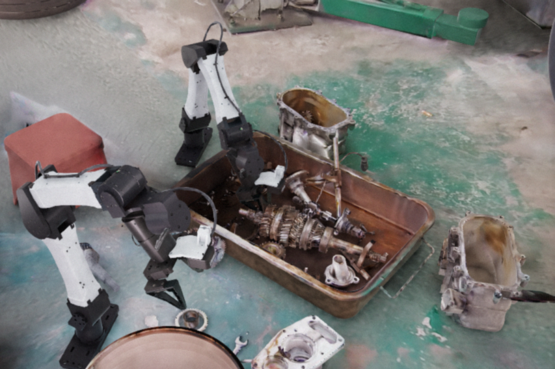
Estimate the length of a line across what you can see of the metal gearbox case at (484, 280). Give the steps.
Real size ≈ 24.3 cm
Opposite edges: (452, 226), (505, 315)
Size in the image = sqrt((505 - 452)^2 + (315 - 226)^2) = 104 px
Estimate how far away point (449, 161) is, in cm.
214.4
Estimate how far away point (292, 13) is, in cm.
289.4
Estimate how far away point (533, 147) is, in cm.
219.5
